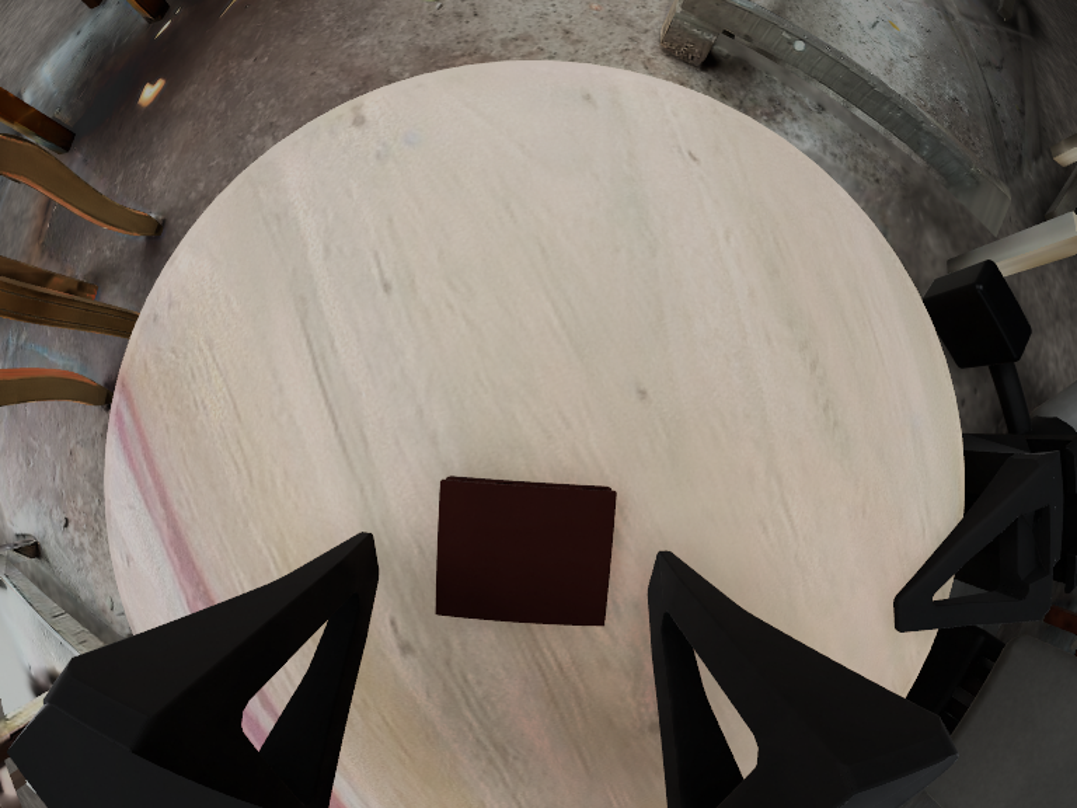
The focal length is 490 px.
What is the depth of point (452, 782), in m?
0.127
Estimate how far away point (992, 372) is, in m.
0.158
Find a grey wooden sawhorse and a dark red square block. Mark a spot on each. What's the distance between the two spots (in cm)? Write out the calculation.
Grey wooden sawhorse: at (804, 48), depth: about 48.9 cm
Dark red square block: at (485, 542), depth: about 11.9 cm
Gap across the image: about 65.2 cm
Depth gap = 48.9 - 11.9 = 37.0 cm
Distance = sqrt(gap across the image^2 + depth gap^2) = sqrt(65.2^2 + 37.0^2) = 75.0 cm
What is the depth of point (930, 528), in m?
0.129
